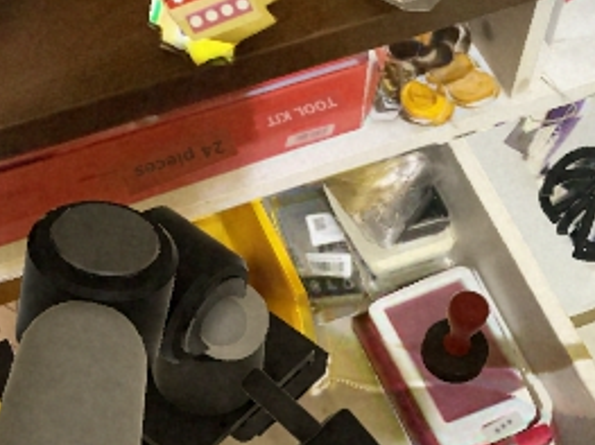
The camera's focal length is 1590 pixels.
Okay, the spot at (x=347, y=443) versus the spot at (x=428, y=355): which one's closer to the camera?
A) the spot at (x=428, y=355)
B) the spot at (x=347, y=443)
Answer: B)
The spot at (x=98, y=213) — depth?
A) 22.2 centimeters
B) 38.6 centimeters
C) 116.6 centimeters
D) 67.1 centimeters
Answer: D)
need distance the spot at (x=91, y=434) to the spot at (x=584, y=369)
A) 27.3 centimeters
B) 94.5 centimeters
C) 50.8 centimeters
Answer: C)
